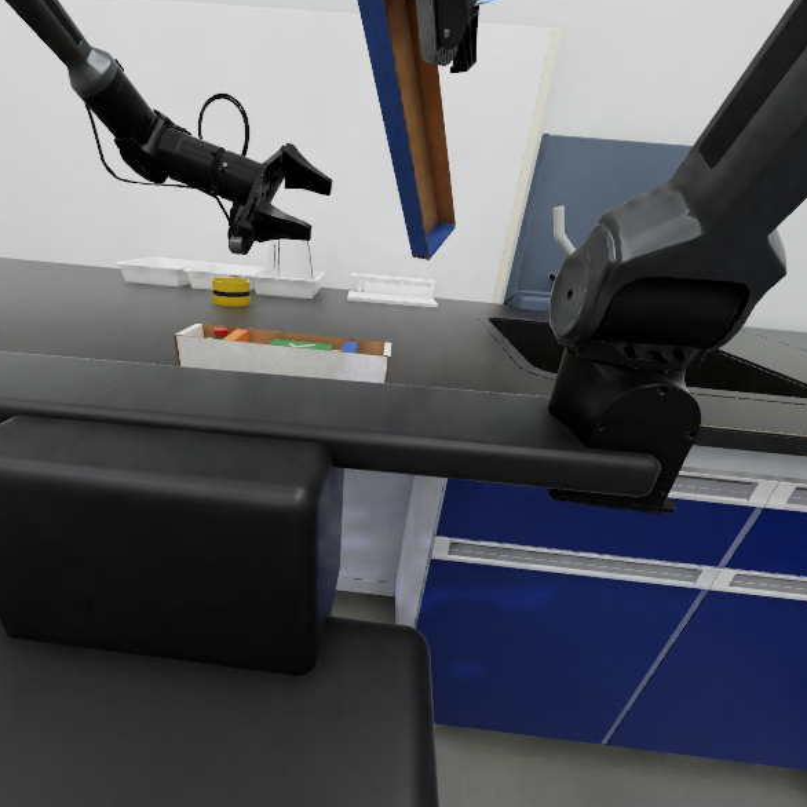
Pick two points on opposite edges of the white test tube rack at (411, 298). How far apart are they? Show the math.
Physical size ≈ 21.1 cm
Opposite edges: (358, 287), (432, 293)
Apparent size = √((432 - 358)² + (293 - 287)²) = 74 px
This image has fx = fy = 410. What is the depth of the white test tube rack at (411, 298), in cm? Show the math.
Depth = focal length · physical size / apparent size = 410 · 21.1 / 74 = 116.9 cm
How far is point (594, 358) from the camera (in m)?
0.258
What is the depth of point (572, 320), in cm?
25.7
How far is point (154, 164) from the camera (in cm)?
52.4
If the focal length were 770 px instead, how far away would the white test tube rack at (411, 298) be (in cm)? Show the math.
Depth = focal length · physical size / apparent size = 770 · 21.1 / 74 = 219.6 cm
